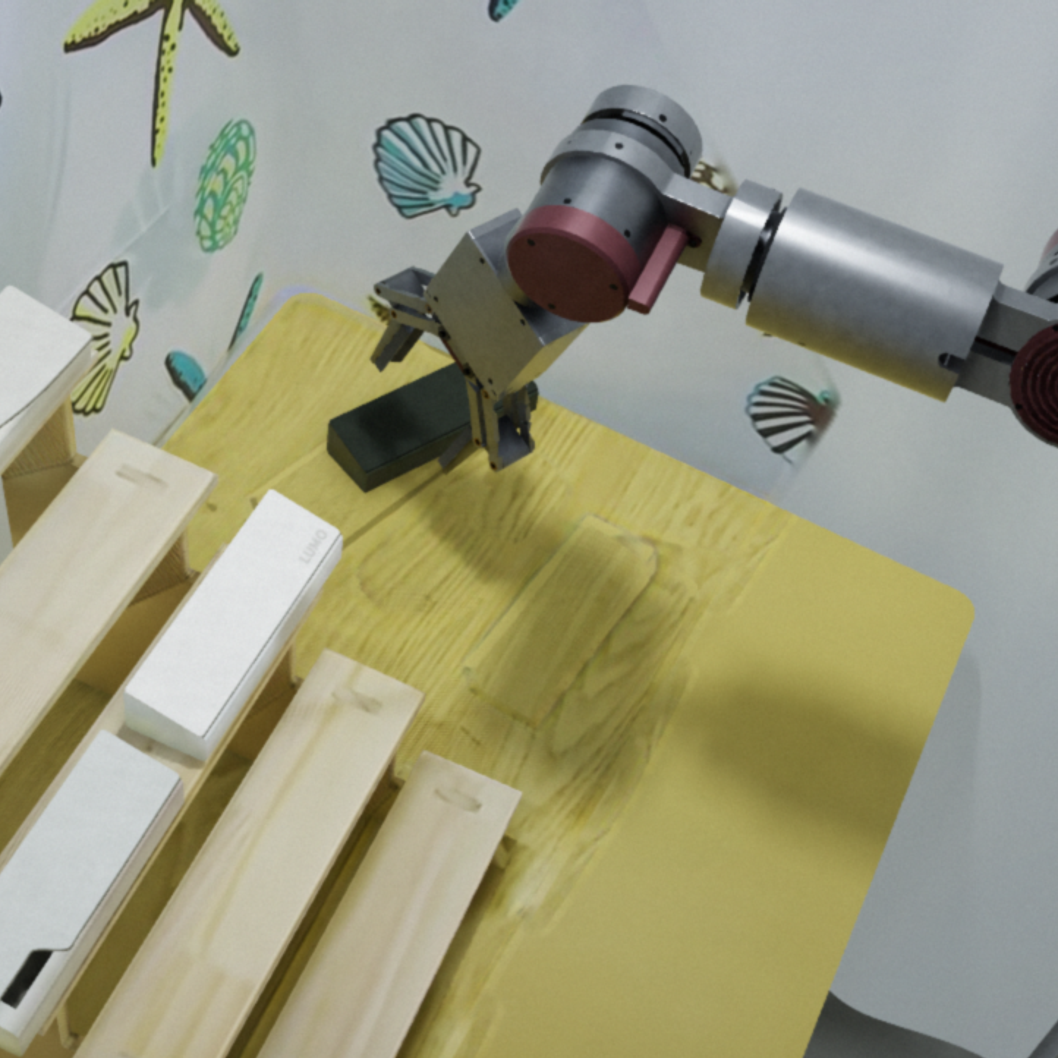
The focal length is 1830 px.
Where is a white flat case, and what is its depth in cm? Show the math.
Position in the image: (24, 932)
Edges: (7, 863), (104, 926)
Size in the image = sqrt((104 - 7)^2 + (926 - 863)^2) = 116 px
Actual size ≈ 5.7 cm
Depth = focal length * actual size / size in the image = 1830 * 5.7 / 116 = 89.9 cm
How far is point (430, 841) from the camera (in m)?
1.089
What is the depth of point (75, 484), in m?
0.996
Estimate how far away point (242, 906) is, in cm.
98.3
